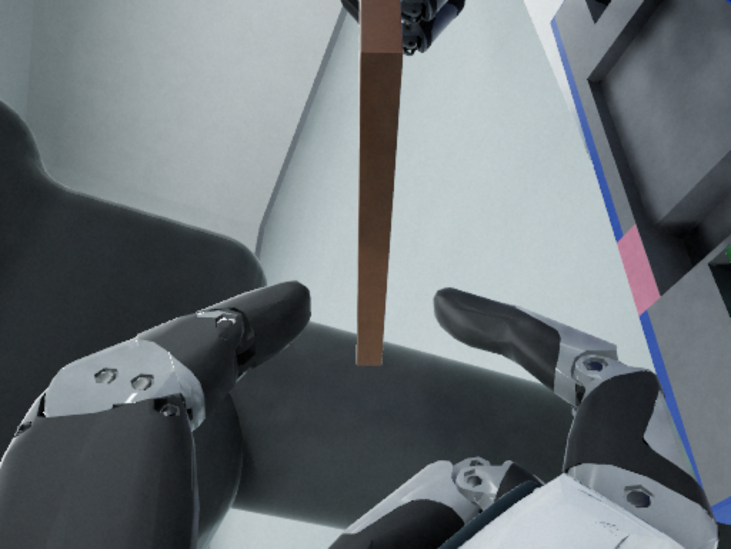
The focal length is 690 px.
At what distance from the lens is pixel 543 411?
0.44 meters

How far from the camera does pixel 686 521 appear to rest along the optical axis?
93mm

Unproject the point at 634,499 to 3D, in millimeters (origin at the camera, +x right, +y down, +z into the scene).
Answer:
(38, 31, 96)

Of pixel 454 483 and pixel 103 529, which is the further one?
pixel 454 483

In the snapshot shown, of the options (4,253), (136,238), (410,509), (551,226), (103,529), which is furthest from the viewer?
(551,226)

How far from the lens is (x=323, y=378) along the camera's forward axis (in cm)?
39.5

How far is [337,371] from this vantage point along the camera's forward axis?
401 mm

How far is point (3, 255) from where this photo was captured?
1.207ft

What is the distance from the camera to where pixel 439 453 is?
0.40m

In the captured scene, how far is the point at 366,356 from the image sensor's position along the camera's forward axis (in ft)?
0.70

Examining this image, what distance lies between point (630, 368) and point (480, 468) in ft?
0.11

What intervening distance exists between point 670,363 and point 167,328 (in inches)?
6.97

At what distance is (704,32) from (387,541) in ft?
0.85

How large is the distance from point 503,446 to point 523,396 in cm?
4.3

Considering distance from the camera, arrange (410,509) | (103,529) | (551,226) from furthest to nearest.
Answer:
1. (551,226)
2. (410,509)
3. (103,529)

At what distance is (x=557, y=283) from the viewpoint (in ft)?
6.28

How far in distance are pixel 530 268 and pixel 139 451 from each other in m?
2.05

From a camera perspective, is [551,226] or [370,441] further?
[551,226]

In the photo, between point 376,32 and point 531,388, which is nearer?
point 376,32

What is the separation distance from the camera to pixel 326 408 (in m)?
0.39

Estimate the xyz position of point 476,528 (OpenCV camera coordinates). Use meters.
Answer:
(0.014, 0.032, 0.087)

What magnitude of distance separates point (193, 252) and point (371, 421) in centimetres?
15.1

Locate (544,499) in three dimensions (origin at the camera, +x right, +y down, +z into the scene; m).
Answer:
(0.023, 0.029, 0.090)
